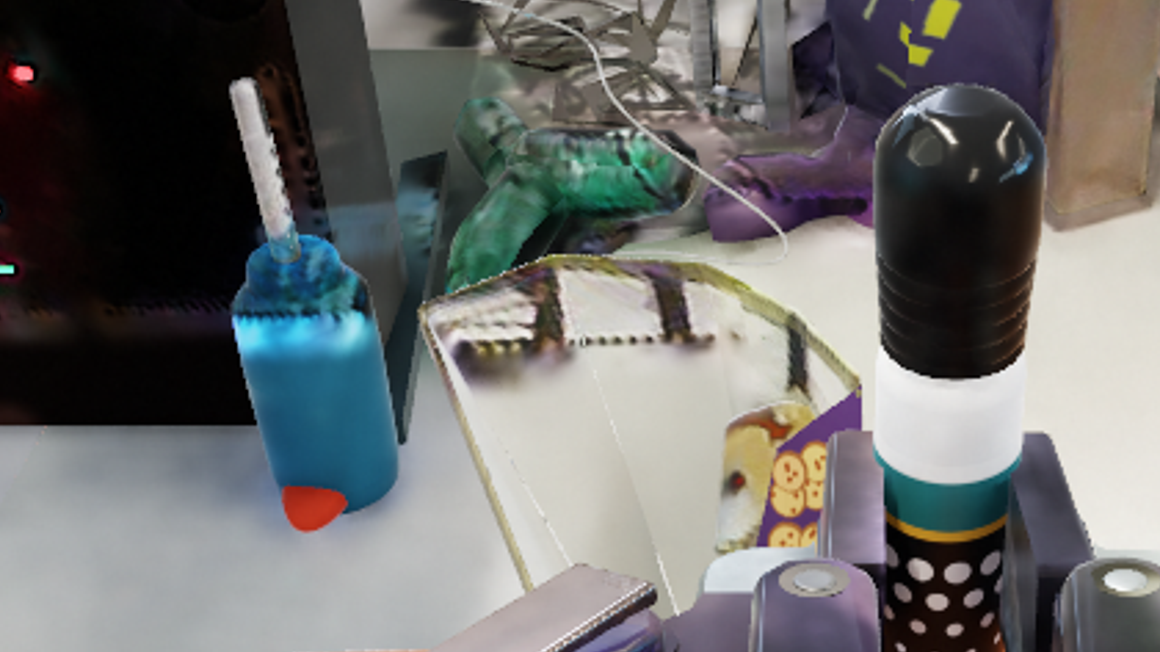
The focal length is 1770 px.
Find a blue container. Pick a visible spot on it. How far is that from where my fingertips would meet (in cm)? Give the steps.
Where the fingertips would meet: pixel (940, 512), depth ≈ 21.5 cm
Blue container: pixel (310, 429), depth ≈ 158.8 cm
Ahead = object depth - fingertip depth = 158.8 - 21.5 = 137.3 cm
Right of the fingertips ≈ -48.6 cm
Down from the fingertips ≈ 1.0 cm
Total distance = √(ahead² + right² + down²) = √(137.3² + (-48.6)² + 1.0²) = 145.7 cm
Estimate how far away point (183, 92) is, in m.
1.550
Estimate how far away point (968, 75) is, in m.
2.035
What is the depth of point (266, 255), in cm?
154.8
